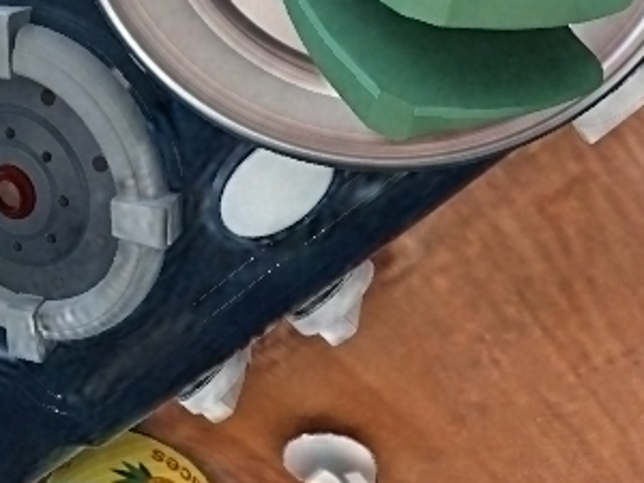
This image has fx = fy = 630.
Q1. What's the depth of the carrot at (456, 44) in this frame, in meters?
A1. About 0.033 meters.

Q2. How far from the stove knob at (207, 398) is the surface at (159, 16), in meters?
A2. About 0.118 meters.

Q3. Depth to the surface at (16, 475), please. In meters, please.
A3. About 0.190 meters.

